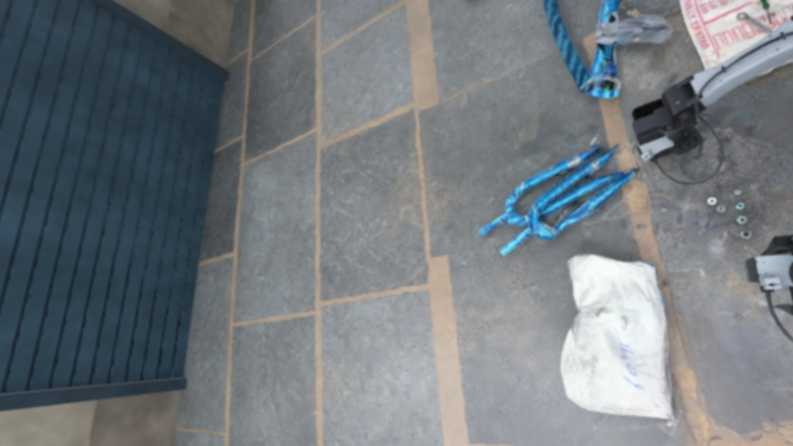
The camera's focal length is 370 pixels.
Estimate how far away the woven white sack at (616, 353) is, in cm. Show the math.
Physical span ≈ 41.5 cm
Edge pixels: (616, 260), (616, 413)
Span in pixels = 413 − 260 = 153 px
Distance = focal length × physical span / span in pixels = 370 × 41.5 / 153 = 100.4 cm
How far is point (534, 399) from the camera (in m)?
1.20
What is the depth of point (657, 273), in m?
1.06
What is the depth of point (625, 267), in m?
1.04
